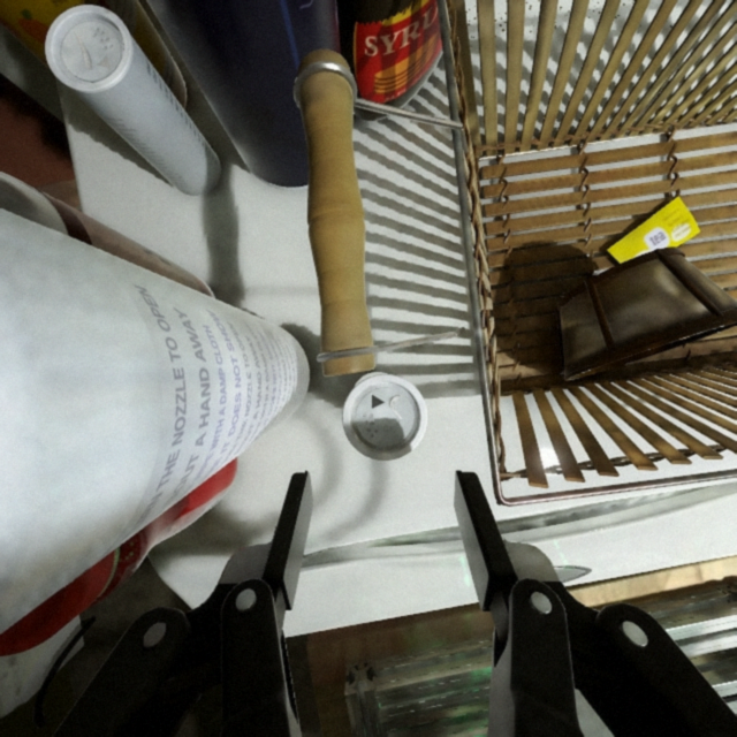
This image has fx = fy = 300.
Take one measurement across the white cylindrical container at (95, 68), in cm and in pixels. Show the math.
Actual size ≈ 3.8 cm
Edges: (111, 126), (161, 77)
Apparent size = √((161 − 111)² + (126 − 77)²) = 70 px
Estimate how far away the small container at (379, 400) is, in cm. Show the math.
Actual size ≈ 4.2 cm
Edges: (365, 455), (404, 379)
Apparent size = √((404 − 365)² + (455 − 379)²) = 85 px
Depth = focal length × actual size ÷ apparent size = 300 × 4.2 ÷ 85 = 14.8 cm
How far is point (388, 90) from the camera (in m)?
0.200
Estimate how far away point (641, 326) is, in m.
0.156
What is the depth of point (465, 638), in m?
0.376
